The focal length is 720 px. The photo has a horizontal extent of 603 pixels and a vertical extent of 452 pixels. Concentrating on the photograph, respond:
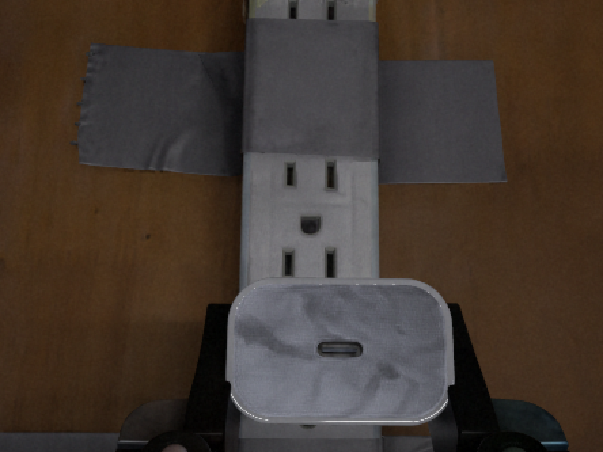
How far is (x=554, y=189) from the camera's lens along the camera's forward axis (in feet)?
0.825

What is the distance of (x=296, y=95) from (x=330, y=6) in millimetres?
37

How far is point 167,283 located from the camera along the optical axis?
0.243m

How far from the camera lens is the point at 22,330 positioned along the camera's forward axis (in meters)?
0.238

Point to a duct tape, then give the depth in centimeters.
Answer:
(356,92), 22.8 centimeters

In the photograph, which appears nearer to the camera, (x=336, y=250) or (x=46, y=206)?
(x=336, y=250)

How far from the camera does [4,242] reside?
0.245 metres

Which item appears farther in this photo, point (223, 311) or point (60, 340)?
point (60, 340)

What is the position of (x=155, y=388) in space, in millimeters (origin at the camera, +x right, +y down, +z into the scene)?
(-48, 53, 234)

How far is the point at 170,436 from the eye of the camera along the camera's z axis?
117mm

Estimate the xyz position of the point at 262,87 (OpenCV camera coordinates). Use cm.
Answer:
(-1.2, -4.4, 22.8)

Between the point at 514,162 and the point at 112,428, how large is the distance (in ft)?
0.537

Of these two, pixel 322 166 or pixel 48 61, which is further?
pixel 48 61

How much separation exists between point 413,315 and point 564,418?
0.413ft

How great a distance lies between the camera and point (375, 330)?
13.4 centimetres

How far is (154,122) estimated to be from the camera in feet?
0.836

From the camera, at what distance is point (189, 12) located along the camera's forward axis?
0.267m

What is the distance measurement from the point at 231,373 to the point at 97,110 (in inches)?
6.06
